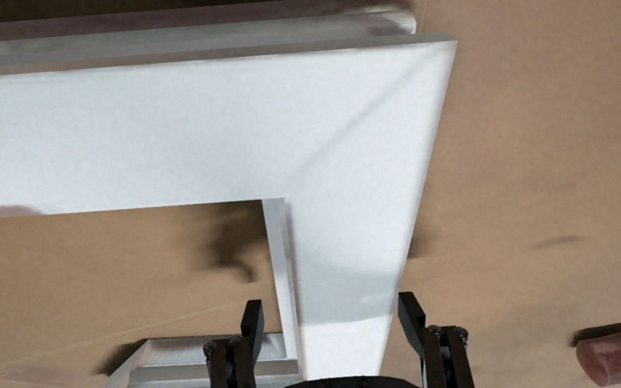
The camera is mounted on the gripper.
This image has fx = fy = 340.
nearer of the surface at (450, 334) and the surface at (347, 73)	The surface at (347, 73).
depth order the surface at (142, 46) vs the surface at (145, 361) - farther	The surface at (145, 361).
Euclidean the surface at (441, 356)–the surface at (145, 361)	185 mm.
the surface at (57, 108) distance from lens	84 mm.
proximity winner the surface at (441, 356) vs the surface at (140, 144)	The surface at (140, 144).
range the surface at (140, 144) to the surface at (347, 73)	57 mm.
